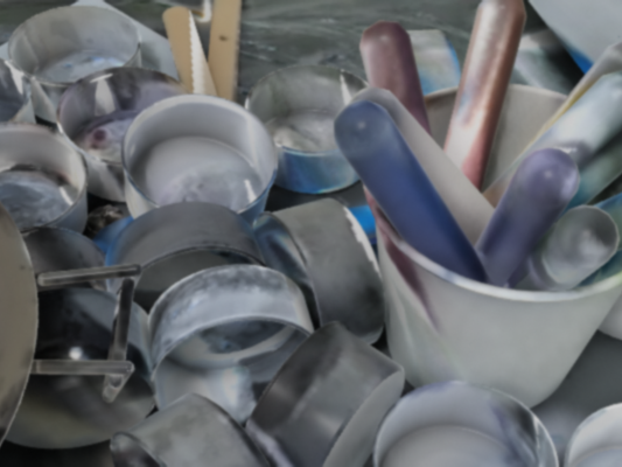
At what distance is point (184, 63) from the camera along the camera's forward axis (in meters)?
0.34

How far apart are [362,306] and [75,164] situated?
0.10 meters

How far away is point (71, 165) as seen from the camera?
0.30 meters

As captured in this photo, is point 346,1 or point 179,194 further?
point 346,1

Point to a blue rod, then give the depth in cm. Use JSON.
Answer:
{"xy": [418, 209], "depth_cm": 20.3}

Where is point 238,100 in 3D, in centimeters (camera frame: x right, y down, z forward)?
(-2.4, -4.5, 33.7)

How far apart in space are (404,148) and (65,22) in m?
0.18

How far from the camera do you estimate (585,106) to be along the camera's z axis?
0.22 m

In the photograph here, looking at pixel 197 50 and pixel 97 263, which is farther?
pixel 197 50

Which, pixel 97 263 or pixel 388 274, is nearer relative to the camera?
pixel 388 274

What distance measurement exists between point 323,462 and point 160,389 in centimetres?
5.3

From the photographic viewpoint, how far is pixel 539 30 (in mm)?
369

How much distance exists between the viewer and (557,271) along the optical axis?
192 millimetres

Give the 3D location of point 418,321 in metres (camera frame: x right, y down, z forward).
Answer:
(0.025, 0.021, 0.232)

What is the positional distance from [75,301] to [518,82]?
0.617 feet

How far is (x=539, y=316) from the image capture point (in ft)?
0.70

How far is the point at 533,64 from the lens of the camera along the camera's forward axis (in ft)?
1.16

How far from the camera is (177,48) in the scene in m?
0.35
